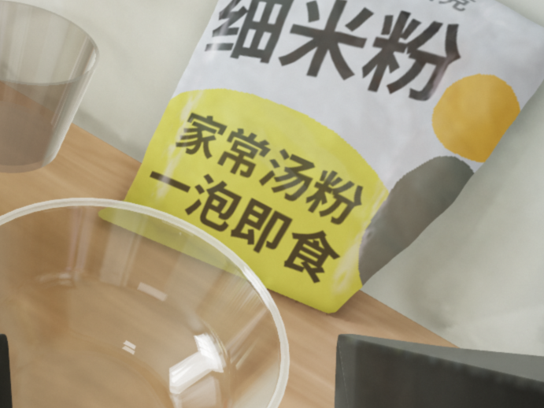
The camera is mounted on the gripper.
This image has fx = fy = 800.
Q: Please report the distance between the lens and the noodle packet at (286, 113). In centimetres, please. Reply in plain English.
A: 36.1 cm, roughly.
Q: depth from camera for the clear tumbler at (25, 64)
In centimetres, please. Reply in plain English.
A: Roughly 42.9 cm from the viewpoint.
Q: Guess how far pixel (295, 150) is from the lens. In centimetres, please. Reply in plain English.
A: 36.4 cm.
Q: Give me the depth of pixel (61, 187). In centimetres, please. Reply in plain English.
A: That's 40.4 cm.
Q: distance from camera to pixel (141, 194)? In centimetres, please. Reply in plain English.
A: Close to 39.9 cm.
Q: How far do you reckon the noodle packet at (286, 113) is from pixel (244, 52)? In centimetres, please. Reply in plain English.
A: It's about 3.4 cm.
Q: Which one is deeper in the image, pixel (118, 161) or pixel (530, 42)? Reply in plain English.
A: Pixel (118, 161) sits farther back.
